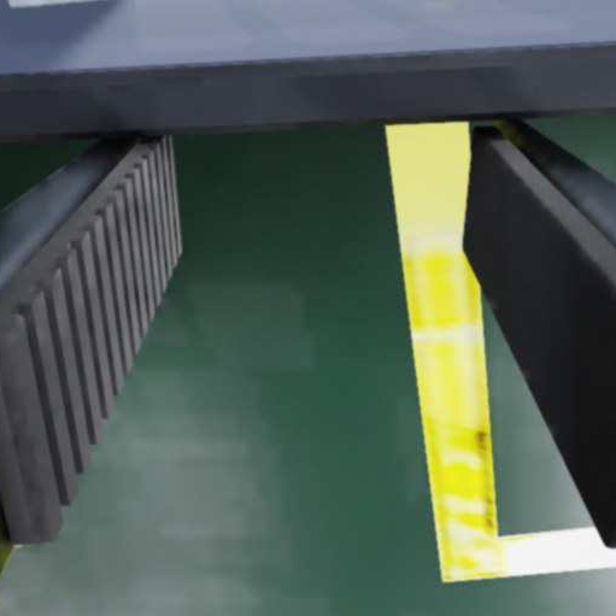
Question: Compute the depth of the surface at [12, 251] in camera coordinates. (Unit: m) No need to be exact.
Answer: The depth is 0.06 metres.

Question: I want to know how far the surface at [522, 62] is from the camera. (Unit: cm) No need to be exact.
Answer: Estimated at 9 centimetres.

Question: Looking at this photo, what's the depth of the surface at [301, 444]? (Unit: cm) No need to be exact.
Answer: It's roughly 24 centimetres from the lens.

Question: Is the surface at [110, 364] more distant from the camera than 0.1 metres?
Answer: no

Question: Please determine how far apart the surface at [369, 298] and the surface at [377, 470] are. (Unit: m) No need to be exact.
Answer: Estimated: 0.07 metres.

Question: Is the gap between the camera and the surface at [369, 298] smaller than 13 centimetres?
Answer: no

